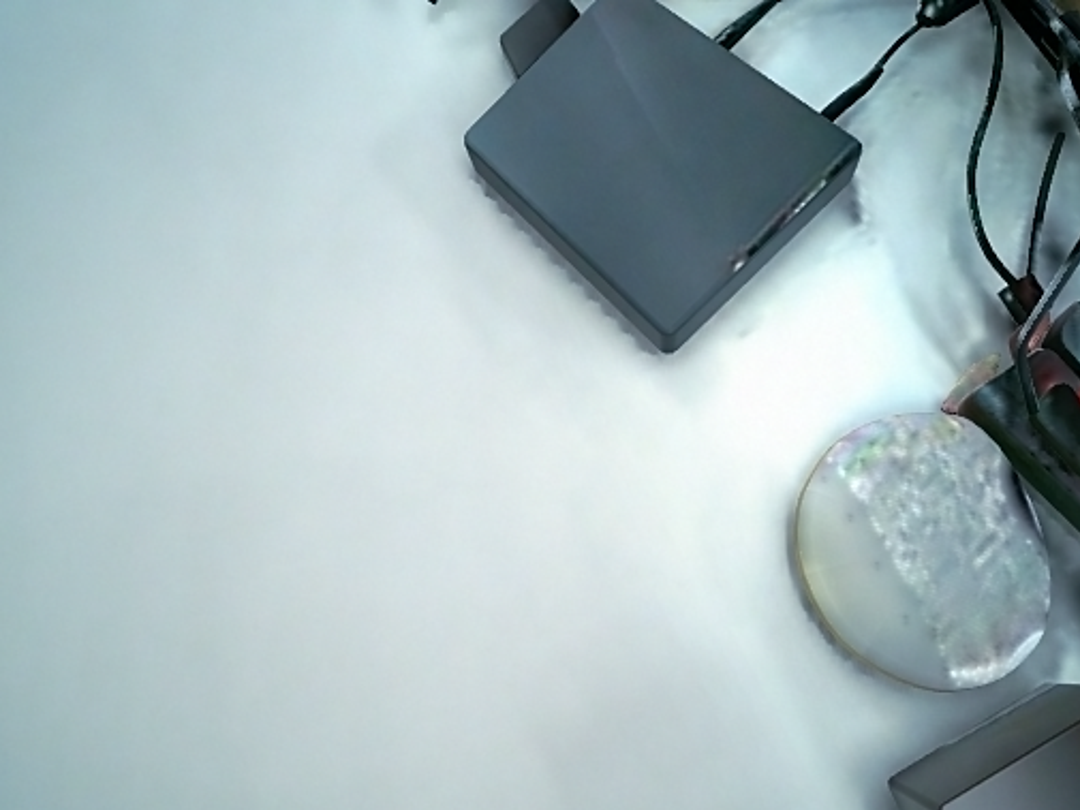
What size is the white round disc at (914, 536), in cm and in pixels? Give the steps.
Physical size: about 11.3 cm
Endpoints: (876, 421), (966, 690)
Size in pixels = sqrt((966 - 876)^2 + (690 - 421)^2) = 284 px
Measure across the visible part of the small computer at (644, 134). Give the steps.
Physical size: about 15.0 cm
Endpoints: (553, 45), (771, 258)
Size in pixels = sqrt((771 - 553)^2 + (258 - 45)^2) = 305 px
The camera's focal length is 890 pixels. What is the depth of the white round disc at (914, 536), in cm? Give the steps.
Distance from the camera = focal length * physical size / size in pixels = 890 * 11.3 / 284 = 35.4 cm
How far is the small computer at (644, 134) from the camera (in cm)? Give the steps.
Distance from the camera = focal length * physical size / size in pixels = 890 * 15.0 / 305 = 43.8 cm
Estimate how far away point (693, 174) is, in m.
0.41
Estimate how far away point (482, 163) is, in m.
0.43
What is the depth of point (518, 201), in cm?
42.6
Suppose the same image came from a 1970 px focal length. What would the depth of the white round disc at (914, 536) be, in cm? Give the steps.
Distance from the camera = focal length * physical size / size in pixels = 1970 * 11.3 / 284 = 78.4 cm
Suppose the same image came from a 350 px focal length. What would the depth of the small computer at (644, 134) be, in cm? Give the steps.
Distance from the camera = focal length * physical size / size in pixels = 350 * 15.0 / 305 = 17.2 cm
